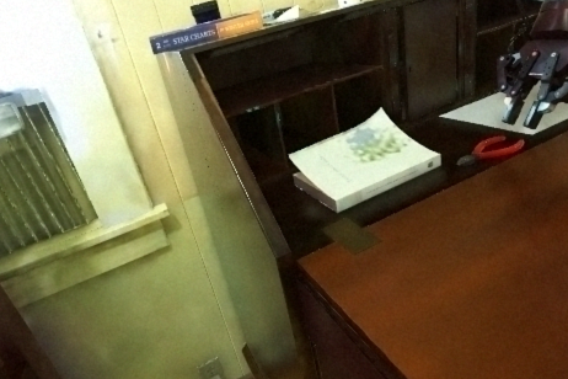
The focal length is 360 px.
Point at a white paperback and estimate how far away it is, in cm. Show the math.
Location: (335, 163)
Edge pixels: (300, 188), (409, 137)
Apparent span = √((409 − 300)² + (188 − 137)²) = 120 px
True span ≈ 20.4 cm
Depth = focal length × true span ÷ apparent span = 360 × 20.4 ÷ 120 = 61.2 cm
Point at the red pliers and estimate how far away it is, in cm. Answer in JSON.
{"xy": [461, 163], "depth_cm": 54.6}
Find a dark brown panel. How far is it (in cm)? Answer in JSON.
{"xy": [424, 92], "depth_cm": 74.7}
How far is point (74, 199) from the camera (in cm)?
87.8
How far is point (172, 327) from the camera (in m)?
1.03
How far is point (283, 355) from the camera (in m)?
0.58
